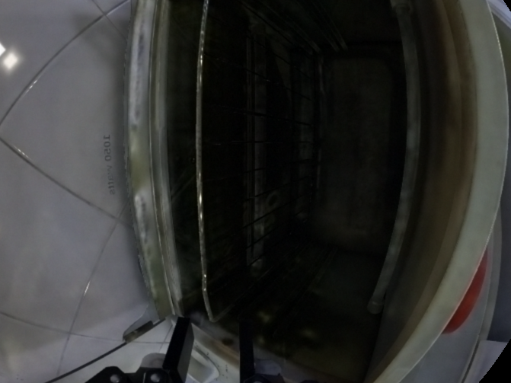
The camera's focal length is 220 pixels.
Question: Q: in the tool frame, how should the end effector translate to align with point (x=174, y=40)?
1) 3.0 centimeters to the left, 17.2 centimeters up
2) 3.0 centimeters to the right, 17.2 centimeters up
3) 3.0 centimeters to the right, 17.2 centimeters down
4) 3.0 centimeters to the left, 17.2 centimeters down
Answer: 1

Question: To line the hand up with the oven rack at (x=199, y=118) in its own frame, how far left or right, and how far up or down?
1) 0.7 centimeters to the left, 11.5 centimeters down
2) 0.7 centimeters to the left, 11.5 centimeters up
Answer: 2

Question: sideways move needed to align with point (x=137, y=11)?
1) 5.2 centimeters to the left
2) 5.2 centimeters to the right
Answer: 1

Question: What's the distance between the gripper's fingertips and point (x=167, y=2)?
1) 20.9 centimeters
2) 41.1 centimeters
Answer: 1

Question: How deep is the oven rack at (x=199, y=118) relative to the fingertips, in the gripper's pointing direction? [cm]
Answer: 2.7 centimeters.

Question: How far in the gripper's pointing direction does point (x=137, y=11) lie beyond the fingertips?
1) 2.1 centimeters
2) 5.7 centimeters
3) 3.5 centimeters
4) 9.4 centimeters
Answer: 3

